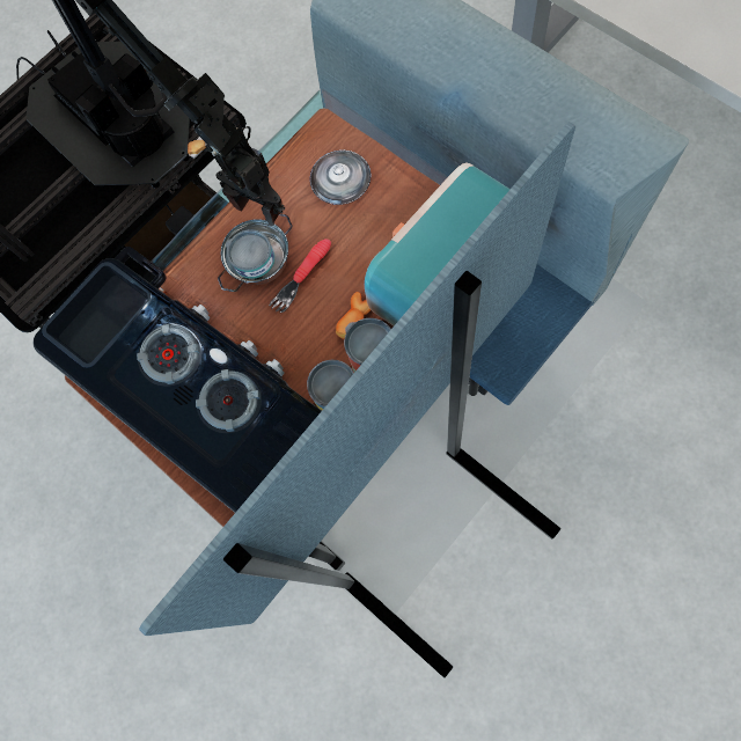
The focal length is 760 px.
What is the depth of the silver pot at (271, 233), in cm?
111.8
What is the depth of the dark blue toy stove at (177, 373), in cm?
103.8
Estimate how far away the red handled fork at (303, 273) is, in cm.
113.5
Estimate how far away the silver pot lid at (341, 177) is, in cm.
117.1
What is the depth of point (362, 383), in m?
0.76
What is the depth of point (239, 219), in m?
1.16
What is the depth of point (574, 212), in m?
1.12
